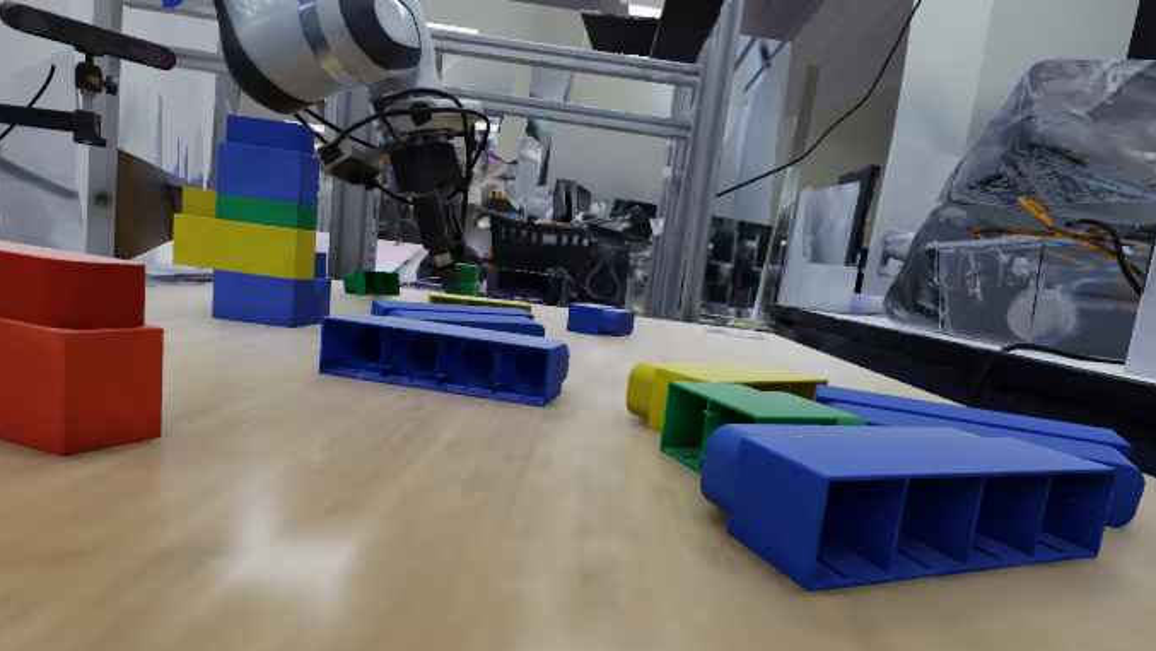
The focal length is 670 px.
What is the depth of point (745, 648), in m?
0.142
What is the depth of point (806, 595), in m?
0.171
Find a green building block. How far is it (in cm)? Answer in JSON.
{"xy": [362, 286], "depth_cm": 86.6}
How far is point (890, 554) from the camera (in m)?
0.186
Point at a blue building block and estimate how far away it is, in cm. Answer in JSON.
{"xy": [270, 310], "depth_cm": 51.1}
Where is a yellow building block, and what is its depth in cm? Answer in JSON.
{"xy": [258, 240], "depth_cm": 50.4}
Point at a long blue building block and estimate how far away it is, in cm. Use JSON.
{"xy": [777, 508], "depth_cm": 18.3}
